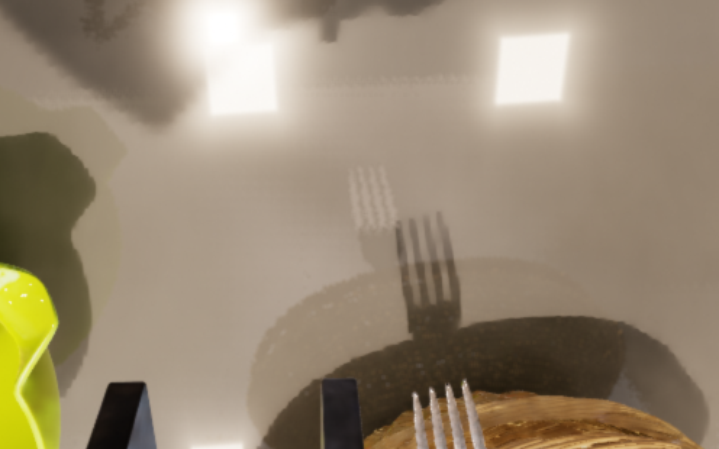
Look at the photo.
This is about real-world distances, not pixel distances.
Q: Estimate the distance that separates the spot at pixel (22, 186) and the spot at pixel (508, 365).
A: 0.245 m
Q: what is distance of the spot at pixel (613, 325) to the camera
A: 0.368 m
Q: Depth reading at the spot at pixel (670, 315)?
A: 0.369 m
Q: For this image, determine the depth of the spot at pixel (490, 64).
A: 0.298 m
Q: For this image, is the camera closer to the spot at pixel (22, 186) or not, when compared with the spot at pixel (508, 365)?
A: yes
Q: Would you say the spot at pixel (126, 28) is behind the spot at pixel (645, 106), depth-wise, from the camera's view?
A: no
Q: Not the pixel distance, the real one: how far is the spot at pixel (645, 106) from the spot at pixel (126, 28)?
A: 0.212 m
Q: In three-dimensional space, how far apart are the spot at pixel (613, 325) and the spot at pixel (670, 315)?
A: 0.028 m
